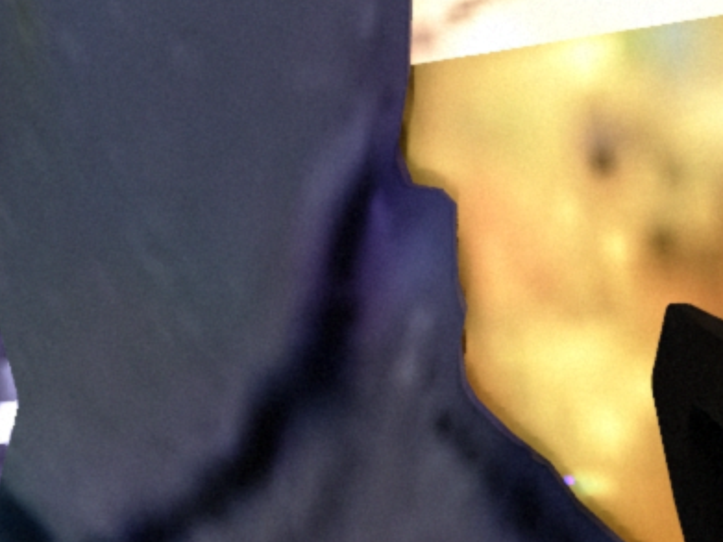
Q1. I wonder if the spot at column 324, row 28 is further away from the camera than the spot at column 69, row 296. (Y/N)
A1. N.

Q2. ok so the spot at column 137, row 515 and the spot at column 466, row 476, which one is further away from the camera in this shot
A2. The spot at column 137, row 515.

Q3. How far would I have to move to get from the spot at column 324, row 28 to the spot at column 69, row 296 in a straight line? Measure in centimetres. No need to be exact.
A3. 11 centimeters.

